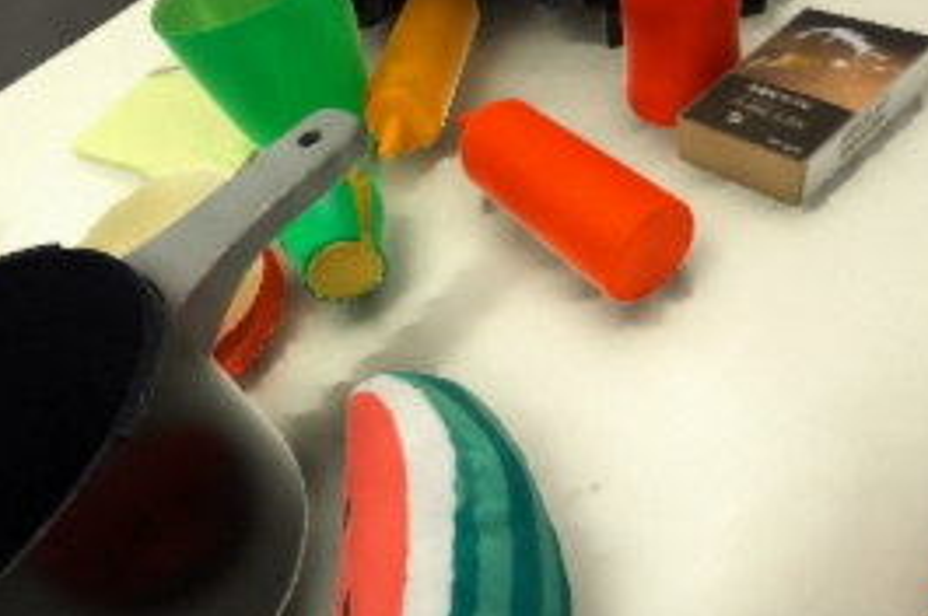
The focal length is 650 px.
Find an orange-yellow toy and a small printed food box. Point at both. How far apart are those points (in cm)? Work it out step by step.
Orange-yellow toy: pixel (453, 12), depth ≈ 29.6 cm
Small printed food box: pixel (782, 152), depth ≈ 20.8 cm
Offset across the image ≈ 14.4 cm
Depth offset = 29.6 - 20.8 = 8.8 cm
Total distance = sqrt(offset across the image^2 + depth offset^2) = sqrt(14.4^2 + 8.8^2) = 16.9 cm
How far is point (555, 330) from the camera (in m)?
0.216
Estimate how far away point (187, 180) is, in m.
0.257
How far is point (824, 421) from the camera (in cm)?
17.5
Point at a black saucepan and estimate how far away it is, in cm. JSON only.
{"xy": [89, 603], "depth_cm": 12.2}
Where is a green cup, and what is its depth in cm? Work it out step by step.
Pixel: (299, 61)
Edges: (186, 72), (357, 29)
Apparent size = sqrt((357 - 186)^2 + (72 - 29)^2) = 176 px
Physical size ≈ 6.8 cm
Distance = focal length * physical size / apparent size = 650 * 6.8 / 176 = 25.1 cm
